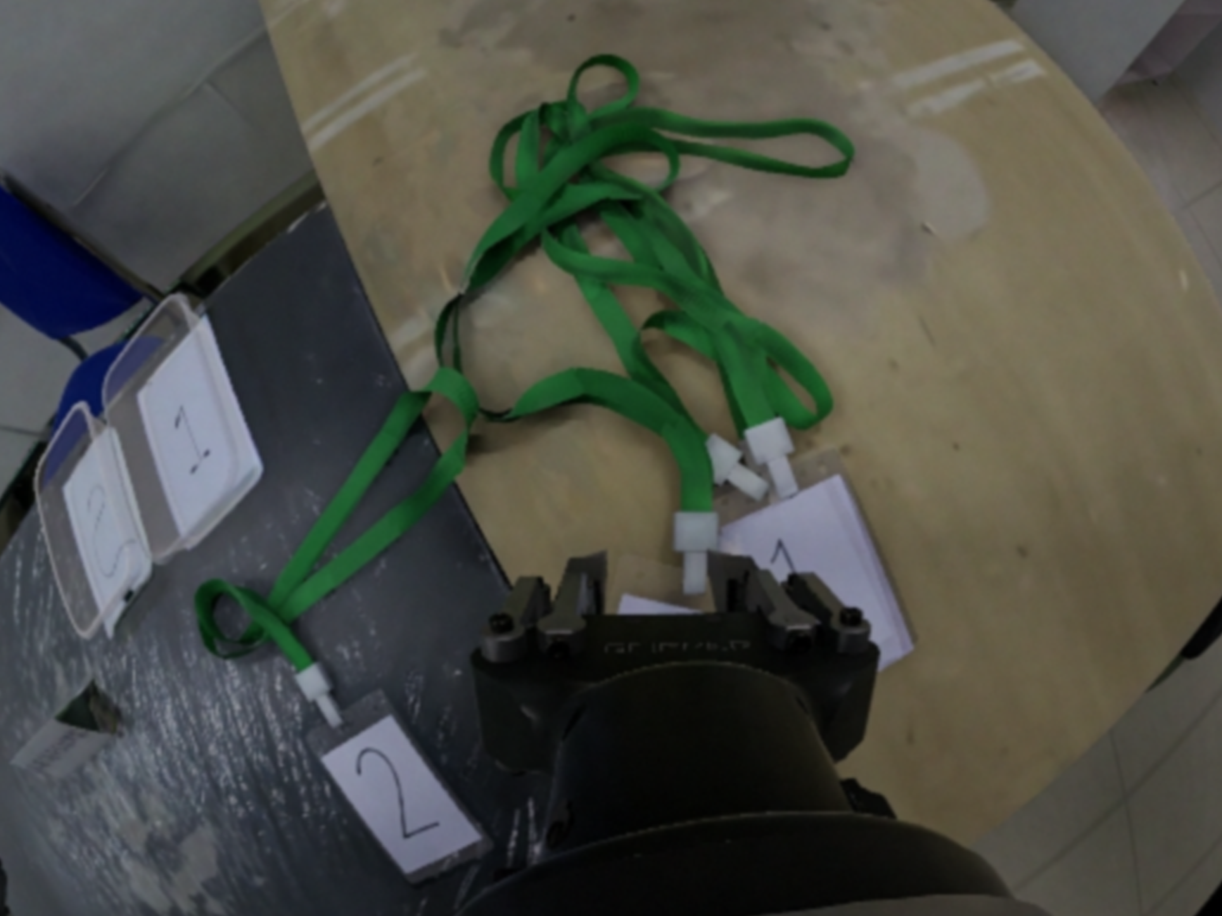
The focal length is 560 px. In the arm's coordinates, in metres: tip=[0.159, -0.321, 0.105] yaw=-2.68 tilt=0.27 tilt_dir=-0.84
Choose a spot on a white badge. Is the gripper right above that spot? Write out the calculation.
White badge: at (385, 753)
Where the gripper would land: (658, 549)
Error right in the picture ≈ -0.163 m
Error up in the picture ≈ -0.127 m
Picture right, in the arm's axes = (cos(yaw), sin(yaw)) = (cos(-2.68), sin(-2.68)) = (-0.895, -0.445)
Picture up, in the arm's axes = (-sin(yaw), cos(yaw)) = (0.445, -0.895)
Move = error right × picture right + error up × picture up = -0.163 × (-0.895, -0.445) + (-0.127) × (0.445, -0.895) = (0.089, 0.186) m
Goal = tip + move = (0.159, -0.321) + (0.089, 0.186) = (0.248, -0.135) m
Length of the move = √(0.089² + 0.186²) = 0.206 m
Lined up (within 0.02 m)? 0.206 ≥ 0.02, so no
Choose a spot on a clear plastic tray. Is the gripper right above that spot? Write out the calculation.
Clear plastic tray: at (188, 452)
Where the gripper would land: (658, 549)
Error right in the picture ≈ -0.333 m
Error up in the picture ≈ 0.061 m
Picture right, in the arm's axes = (cos(yaw), sin(yaw)) = (cos(-2.68), sin(-2.68)) = (-0.895, -0.445)
Picture up, in the arm's axes = (-sin(yaw), cos(yaw)) = (0.445, -0.895)
Move = error right × picture right + error up × picture up = -0.333 × (-0.895, -0.445) + 0.061 × (0.445, -0.895) = (0.325, 0.094) m
Goal = tip + move = (0.159, -0.321) + (0.325, 0.094) = (0.484, -0.227) m
Length of the move = √(0.325² + 0.094²) = 0.338 m
Lined up (within 0.02 m)? 0.338 ≥ 0.02, so no
